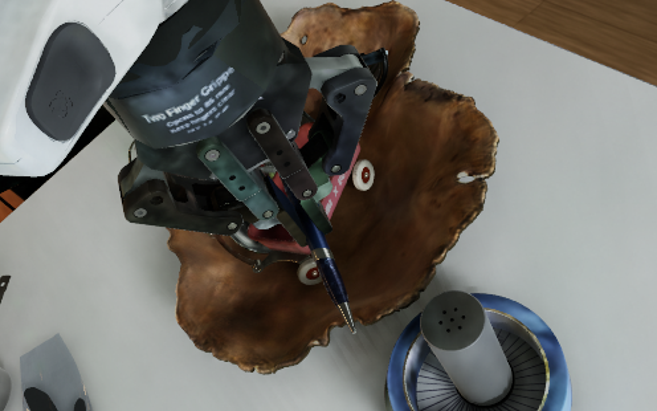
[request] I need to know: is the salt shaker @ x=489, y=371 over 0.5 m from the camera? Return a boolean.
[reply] False
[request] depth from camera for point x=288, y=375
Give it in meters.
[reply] 0.441
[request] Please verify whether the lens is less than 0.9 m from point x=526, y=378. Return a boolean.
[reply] True
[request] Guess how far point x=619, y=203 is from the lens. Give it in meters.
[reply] 0.423
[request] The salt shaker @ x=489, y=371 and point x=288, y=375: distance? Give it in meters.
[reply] 0.148
